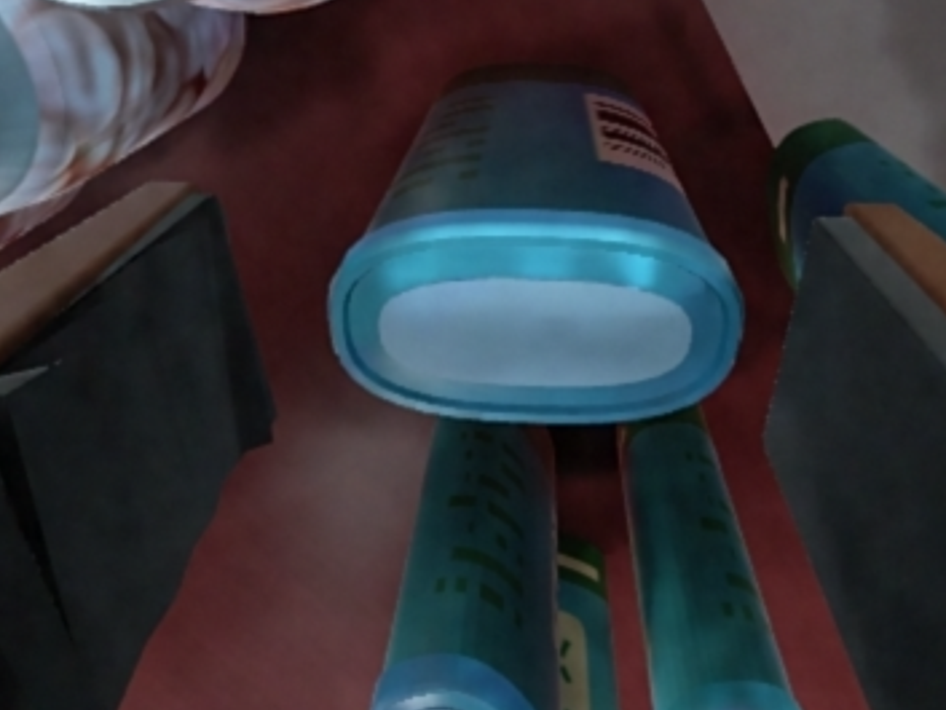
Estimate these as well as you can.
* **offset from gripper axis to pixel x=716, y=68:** Right 34 millimeters, up 9 millimeters
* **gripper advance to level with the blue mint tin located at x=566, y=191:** 12 millimeters
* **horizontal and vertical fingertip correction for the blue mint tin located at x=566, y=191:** Right 5 millimeters, up 9 millimeters
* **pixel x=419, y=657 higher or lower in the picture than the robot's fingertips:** Lower
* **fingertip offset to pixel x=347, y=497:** Left 47 millimeters, down 100 millimeters, forward 78 millimeters
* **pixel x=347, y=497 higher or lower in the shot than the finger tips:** Lower
